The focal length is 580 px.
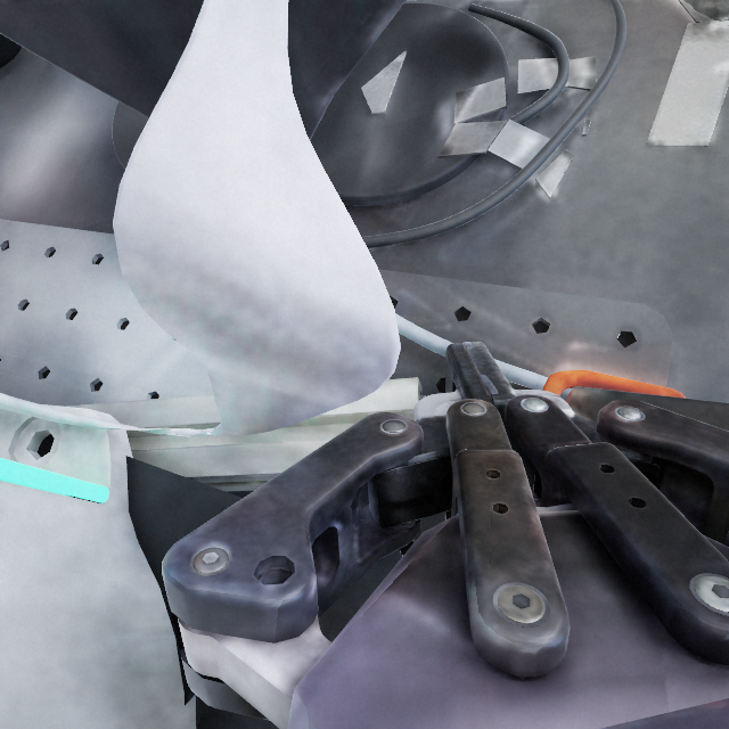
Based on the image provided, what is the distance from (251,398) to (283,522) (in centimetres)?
2.6

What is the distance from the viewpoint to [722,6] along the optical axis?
22.4 cm

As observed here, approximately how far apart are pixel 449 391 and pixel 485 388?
0.083 ft

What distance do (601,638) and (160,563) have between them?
112 millimetres

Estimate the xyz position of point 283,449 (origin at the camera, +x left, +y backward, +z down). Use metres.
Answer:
(0.023, -0.162, 0.024)

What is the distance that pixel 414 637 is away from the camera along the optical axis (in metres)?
0.076

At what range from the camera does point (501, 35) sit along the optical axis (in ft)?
0.818

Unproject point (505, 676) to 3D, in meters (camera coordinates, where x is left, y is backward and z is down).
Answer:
(-0.017, -0.070, 0.038)

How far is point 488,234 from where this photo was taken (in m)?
0.215

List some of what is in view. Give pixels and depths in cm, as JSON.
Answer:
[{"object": "headset", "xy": [261, 193], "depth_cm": 5.4}]

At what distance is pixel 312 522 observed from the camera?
9.9cm

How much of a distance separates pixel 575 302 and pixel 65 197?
9.26 inches

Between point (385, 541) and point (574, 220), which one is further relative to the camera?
point (574, 220)

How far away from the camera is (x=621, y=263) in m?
0.199

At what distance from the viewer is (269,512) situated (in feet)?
0.318

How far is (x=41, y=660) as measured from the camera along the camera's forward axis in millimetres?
110

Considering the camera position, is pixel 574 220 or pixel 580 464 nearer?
pixel 580 464

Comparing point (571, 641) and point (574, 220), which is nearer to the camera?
point (571, 641)
